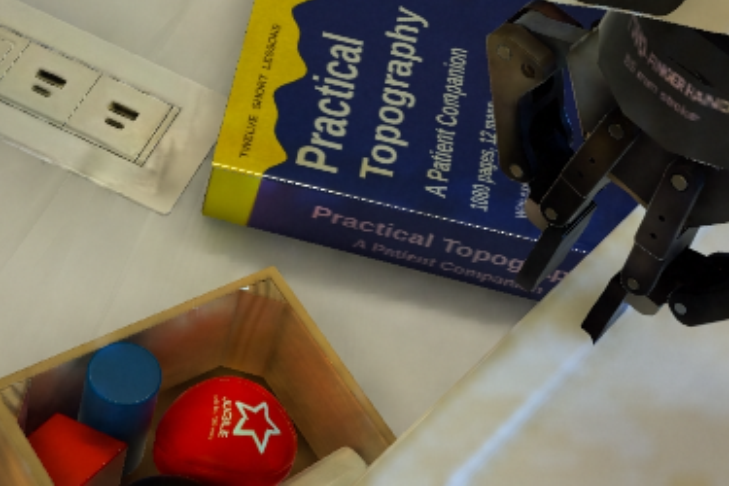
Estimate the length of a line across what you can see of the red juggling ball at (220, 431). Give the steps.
Physical size: about 5.5 cm
Edge pixels: (156, 431), (295, 431)
Size in pixels = 295 - 156 = 139 px
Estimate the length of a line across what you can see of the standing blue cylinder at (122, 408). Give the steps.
Physical size: about 3.0 cm
Edge pixels: (81, 399), (153, 416)
Size in pixels = sqrt((153 - 81)^2 + (416 - 399)^2) = 74 px
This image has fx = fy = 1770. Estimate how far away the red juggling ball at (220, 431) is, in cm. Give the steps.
Distance from the camera = focal length * physical size / size in pixels = 1770 * 5.5 / 139 = 70.0 cm
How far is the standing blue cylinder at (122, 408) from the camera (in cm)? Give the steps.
Distance from the camera = focal length * physical size / size in pixels = 1770 * 3.0 / 74 = 71.8 cm
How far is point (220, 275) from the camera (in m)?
0.800
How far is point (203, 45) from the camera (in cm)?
88.3
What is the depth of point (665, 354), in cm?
64.0
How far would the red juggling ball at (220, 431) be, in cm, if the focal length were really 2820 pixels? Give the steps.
Distance from the camera = focal length * physical size / size in pixels = 2820 * 5.5 / 139 = 111.6 cm
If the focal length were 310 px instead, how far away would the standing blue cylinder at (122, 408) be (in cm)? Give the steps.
Distance from the camera = focal length * physical size / size in pixels = 310 * 3.0 / 74 = 12.6 cm
